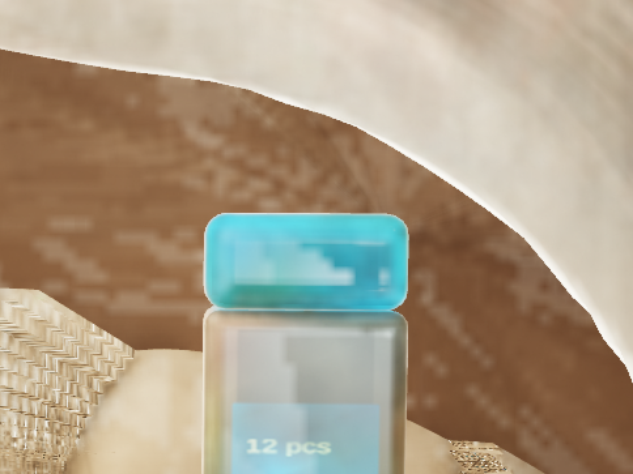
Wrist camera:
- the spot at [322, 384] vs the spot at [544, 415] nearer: spot at [322, 384]
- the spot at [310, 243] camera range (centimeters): 8.6
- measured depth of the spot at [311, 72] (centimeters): 8.5
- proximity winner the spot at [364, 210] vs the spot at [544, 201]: spot at [544, 201]
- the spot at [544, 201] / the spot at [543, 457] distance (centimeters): 16.8
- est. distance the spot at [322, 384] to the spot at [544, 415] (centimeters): 16.4
